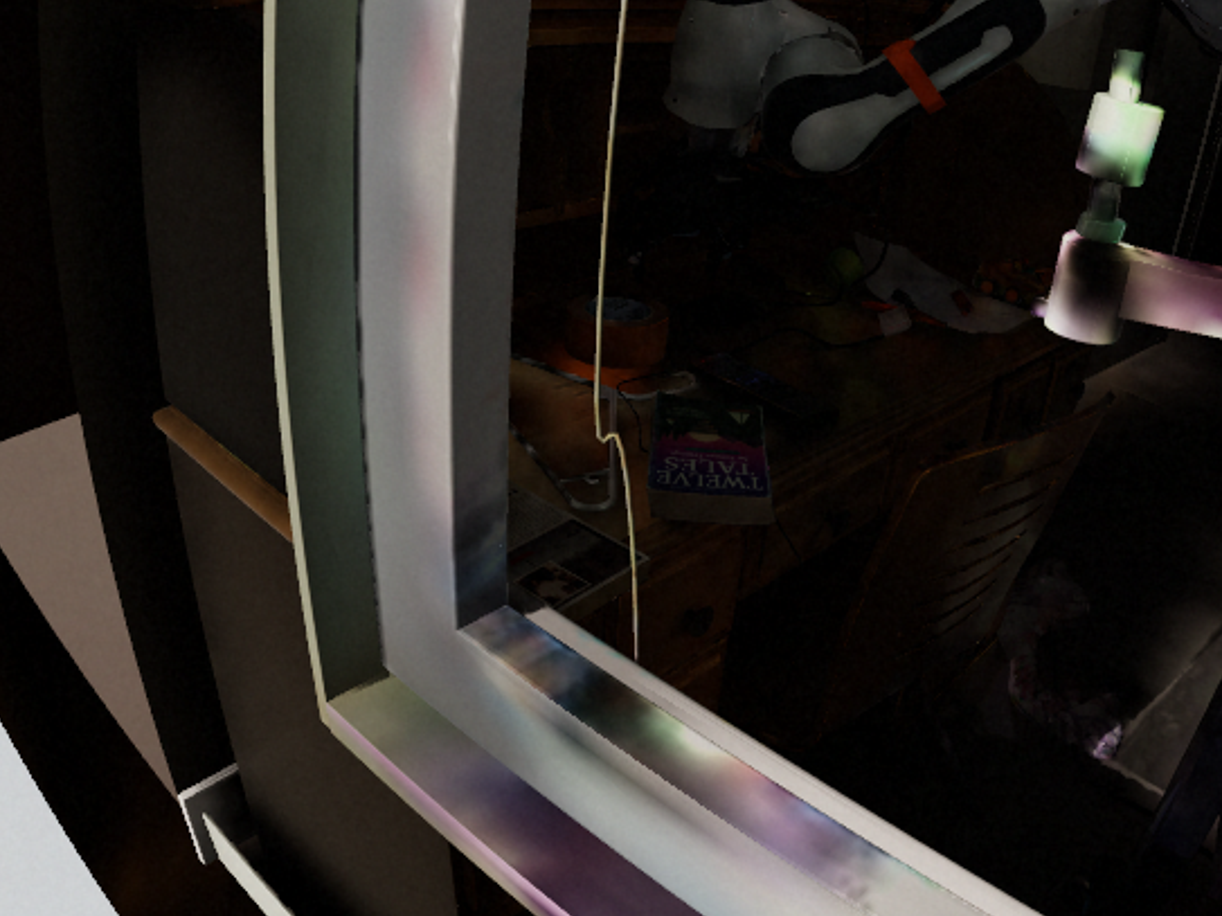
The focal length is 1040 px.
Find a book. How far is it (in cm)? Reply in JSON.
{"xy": [701, 437], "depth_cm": 93.0}
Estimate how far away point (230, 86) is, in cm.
65.8
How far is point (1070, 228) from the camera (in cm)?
152.8
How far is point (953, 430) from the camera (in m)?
1.280
